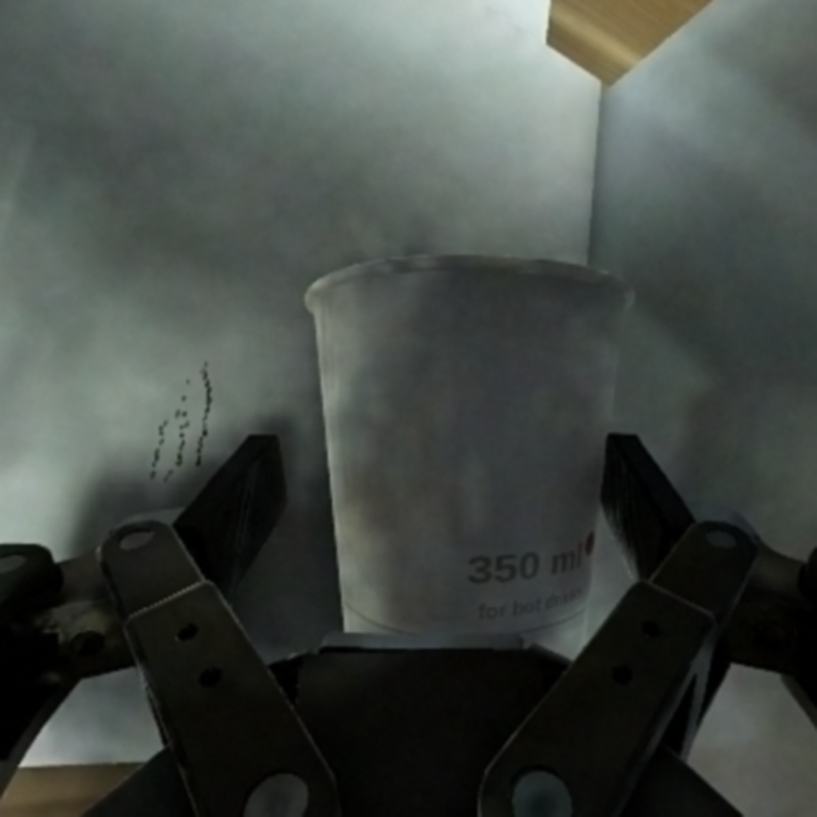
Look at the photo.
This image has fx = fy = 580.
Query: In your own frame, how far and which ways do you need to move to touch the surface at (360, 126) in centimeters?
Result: 3.3 left, 7.9 up, 9.5 forward
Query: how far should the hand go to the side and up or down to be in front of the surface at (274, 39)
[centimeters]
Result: 6.1 left, 10.6 up
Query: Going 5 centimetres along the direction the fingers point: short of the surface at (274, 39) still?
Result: Yes
